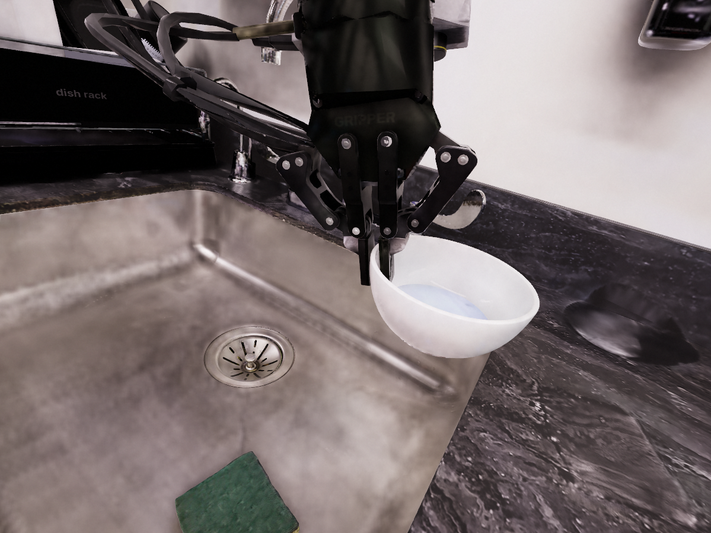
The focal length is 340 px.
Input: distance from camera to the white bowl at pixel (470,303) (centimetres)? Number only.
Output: 28.3
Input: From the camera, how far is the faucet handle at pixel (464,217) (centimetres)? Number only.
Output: 39.8
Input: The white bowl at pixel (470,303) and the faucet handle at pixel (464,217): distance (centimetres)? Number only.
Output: 14.9
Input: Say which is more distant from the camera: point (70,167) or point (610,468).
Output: point (70,167)
